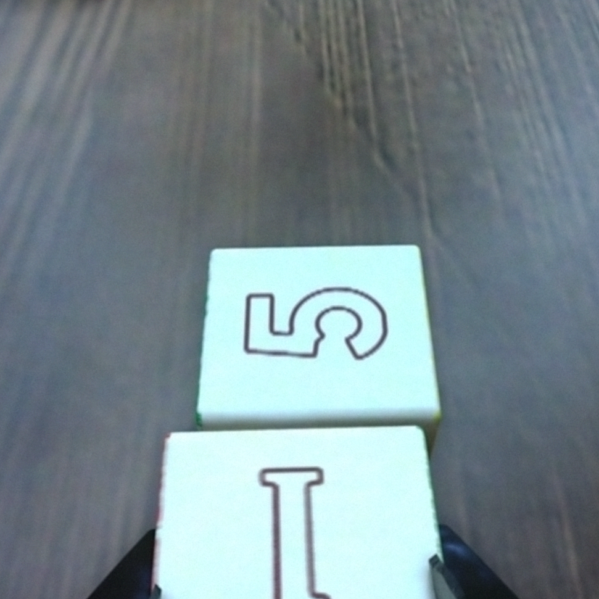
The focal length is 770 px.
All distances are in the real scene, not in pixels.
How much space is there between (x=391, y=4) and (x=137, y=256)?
103 millimetres

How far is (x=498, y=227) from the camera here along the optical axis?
6.07 inches

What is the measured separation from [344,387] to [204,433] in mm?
19

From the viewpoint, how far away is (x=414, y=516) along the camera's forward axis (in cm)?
8.2

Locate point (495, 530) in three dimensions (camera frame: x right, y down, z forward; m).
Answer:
(0.029, 0.035, 0.115)

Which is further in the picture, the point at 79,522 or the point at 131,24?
the point at 131,24

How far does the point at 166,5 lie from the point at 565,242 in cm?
12.4

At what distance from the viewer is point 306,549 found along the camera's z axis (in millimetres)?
79

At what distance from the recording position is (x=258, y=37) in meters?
0.197

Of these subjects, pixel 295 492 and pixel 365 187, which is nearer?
pixel 295 492

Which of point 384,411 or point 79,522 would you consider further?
point 79,522

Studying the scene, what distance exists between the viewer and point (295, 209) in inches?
6.26

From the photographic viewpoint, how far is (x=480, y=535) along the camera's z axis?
115mm

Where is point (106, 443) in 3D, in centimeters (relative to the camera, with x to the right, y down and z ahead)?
(-3.2, 2.4, 12.6)

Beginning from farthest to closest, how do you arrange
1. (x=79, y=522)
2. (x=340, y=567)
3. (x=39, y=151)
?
(x=39, y=151)
(x=79, y=522)
(x=340, y=567)

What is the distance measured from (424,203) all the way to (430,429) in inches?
2.92

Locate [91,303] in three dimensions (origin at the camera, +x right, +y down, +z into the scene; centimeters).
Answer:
(-3.9, 0.1, 14.5)

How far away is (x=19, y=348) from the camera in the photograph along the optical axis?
0.139 meters

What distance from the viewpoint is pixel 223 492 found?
8.3 centimetres

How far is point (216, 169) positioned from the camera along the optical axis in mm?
167

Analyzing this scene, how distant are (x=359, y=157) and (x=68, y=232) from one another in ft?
0.208

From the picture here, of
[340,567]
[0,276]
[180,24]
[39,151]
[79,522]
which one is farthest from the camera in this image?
[180,24]
